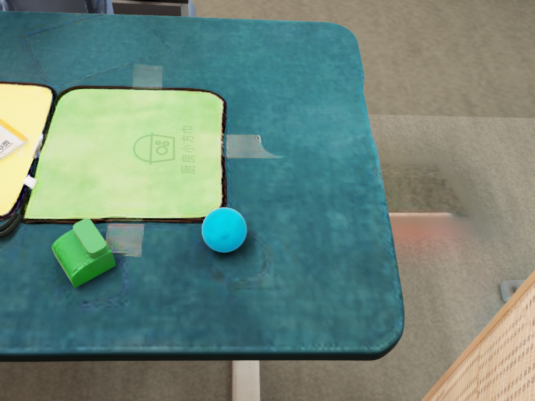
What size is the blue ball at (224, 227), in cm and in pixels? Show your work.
Actual size ≈ 6.3 cm
Opposite edges: (224, 207), (224, 252)
Size in the image = 252 - 207 = 45 px
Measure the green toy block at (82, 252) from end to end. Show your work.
Actual size ≈ 7.2 cm
Opposite edges: (69, 231), (97, 275)
Size in the image = √((97 - 69)² + (275 - 231)²) = 52 px
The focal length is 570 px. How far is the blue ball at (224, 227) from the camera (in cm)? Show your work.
Depth = focal length · actual size / size in the image = 570 · 6.3 / 45 = 79.8 cm
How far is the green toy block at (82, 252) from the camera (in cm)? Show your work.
Depth = focal length · actual size / size in the image = 570 · 7.2 / 52 = 78.9 cm
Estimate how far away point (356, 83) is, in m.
1.06
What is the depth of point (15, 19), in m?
1.11
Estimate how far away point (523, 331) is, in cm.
83.2
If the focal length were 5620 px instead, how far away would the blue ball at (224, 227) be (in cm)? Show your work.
Depth = focal length · actual size / size in the image = 5620 · 6.3 / 45 = 786.8 cm
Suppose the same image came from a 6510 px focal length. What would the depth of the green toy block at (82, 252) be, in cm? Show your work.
Depth = focal length · actual size / size in the image = 6510 · 7.2 / 52 = 901.4 cm
